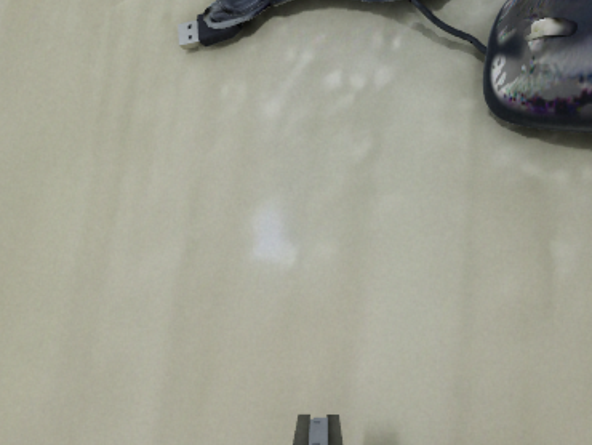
Q: For this photo, is point column 344, row 45 or point column 437, row 263 closer to the camera?
A: Point column 437, row 263.
Q: From the camera, how far is point column 402, row 21? A rough figure will do.
A: 24 cm.
Q: How much distance separates the camera from point column 71, row 397? A rough figure will do.
A: 27 cm.
Q: depth of point column 108, row 357
A rough figure will do.
A: 26 cm.
Q: Range to point column 263, row 319? A rough figure will do.
A: 24 cm.
Q: 50 cm: is point column 248, row 343 farther than that from the camera?
A: No.
